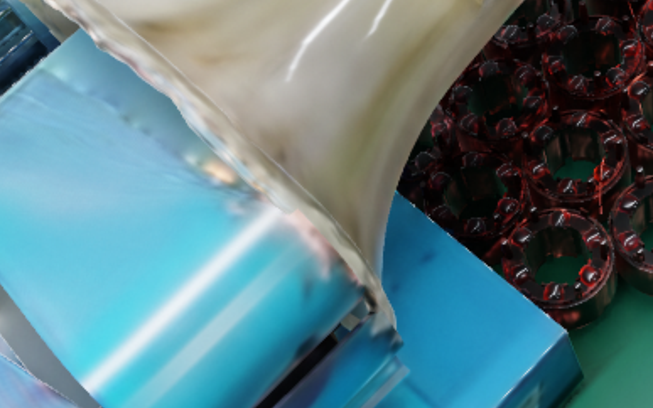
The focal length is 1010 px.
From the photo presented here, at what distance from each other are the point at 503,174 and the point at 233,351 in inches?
8.33

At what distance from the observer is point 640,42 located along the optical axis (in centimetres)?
47.4

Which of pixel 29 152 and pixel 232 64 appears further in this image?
pixel 29 152

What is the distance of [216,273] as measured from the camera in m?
0.288

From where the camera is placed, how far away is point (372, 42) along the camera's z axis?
33.9cm

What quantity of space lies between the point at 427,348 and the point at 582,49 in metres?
0.183

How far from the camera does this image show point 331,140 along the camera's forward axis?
32.1cm

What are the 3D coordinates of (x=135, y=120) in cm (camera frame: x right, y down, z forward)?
(-6.0, -2.6, 33.0)

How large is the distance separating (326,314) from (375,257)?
0.042 metres

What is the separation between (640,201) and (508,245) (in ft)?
0.203

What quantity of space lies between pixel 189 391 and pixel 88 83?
12.0cm

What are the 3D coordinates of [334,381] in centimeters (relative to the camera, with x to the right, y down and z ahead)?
(0.3, 5.9, 33.2)

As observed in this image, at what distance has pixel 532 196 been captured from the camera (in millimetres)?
471

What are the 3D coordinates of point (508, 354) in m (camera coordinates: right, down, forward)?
(0.073, 0.061, 0.399)

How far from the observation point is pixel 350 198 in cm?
32.3

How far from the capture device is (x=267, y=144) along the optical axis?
0.299 metres

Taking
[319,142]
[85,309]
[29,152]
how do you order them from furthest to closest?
1. [29,152]
2. [319,142]
3. [85,309]

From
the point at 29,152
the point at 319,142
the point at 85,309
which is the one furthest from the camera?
the point at 29,152

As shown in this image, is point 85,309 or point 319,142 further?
point 319,142

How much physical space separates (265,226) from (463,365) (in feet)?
0.479

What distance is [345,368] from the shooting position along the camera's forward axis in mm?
332

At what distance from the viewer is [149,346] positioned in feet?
0.930
